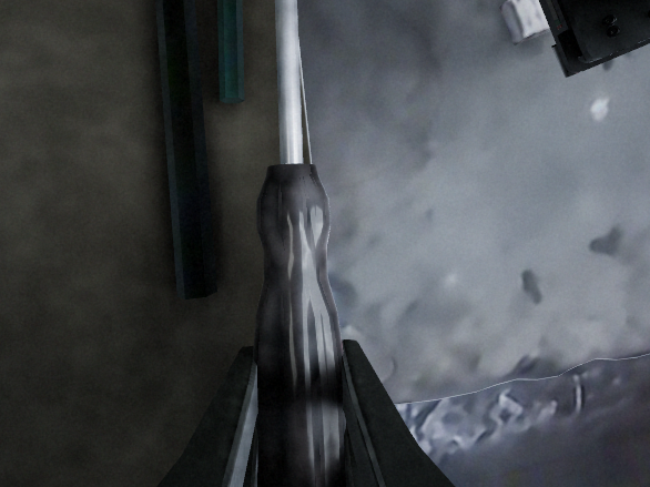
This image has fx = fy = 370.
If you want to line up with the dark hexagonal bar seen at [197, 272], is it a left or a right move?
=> left
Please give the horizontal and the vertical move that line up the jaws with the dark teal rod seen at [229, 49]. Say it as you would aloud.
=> twenty-one millimetres left, then sixty-eight millimetres up
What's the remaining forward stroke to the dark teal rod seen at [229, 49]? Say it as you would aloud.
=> fifty-nine millimetres
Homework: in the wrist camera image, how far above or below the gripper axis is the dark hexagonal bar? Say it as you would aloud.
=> eleven millimetres up
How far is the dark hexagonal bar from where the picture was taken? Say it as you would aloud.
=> one hundred nine millimetres
